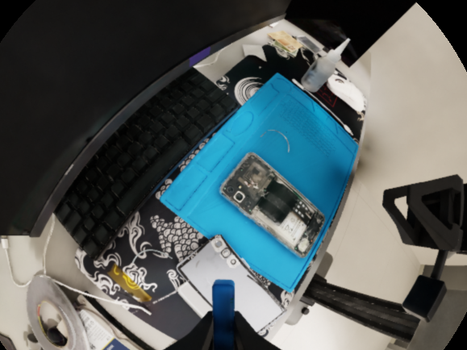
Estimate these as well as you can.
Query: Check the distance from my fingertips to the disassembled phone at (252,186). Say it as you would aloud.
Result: eighteen centimetres
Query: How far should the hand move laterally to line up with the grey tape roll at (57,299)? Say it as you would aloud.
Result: twenty-four centimetres to the left
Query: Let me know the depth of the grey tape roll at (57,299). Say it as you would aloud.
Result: sixteen centimetres
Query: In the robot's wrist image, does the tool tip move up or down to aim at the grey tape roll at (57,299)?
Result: down
